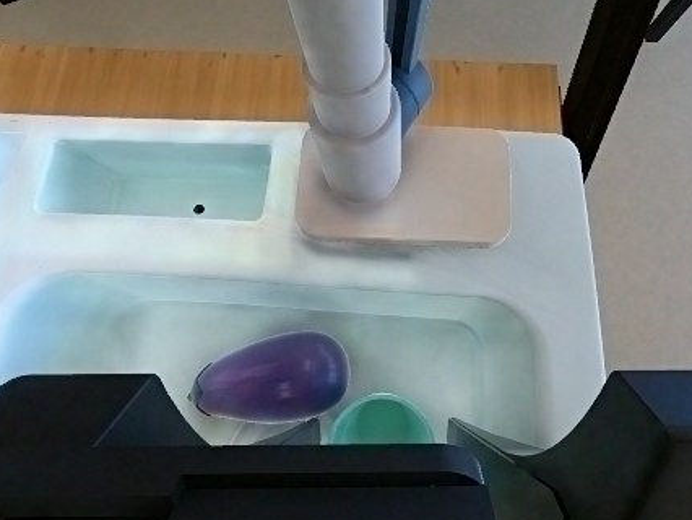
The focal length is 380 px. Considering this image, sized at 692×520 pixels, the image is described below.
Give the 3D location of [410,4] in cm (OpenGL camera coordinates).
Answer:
(1.7, 6.5, -9.4)

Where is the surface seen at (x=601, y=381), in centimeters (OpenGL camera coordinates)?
(9.5, -4.4, -13.1)

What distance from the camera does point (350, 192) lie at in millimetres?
140

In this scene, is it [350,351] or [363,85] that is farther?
[350,351]

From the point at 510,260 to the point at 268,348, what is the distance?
10.9 cm

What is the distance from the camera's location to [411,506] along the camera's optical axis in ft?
0.11

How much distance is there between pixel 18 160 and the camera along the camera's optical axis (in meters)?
0.18

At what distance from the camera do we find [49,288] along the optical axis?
0.560ft

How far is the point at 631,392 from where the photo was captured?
0.141ft

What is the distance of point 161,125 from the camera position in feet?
0.57

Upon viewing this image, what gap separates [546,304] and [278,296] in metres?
0.11

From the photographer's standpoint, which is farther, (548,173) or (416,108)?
(548,173)

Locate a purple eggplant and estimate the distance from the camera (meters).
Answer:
(309, 366), 0.162 meters

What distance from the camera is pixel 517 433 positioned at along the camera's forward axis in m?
0.15

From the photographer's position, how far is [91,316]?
19.7cm

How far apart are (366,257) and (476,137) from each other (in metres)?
0.07

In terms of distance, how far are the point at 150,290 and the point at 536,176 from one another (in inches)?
7.14
